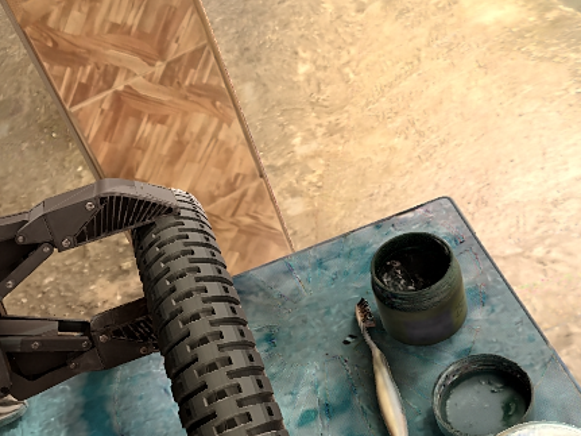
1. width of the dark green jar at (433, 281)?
3.4 inches
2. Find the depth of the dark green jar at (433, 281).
36.1 inches
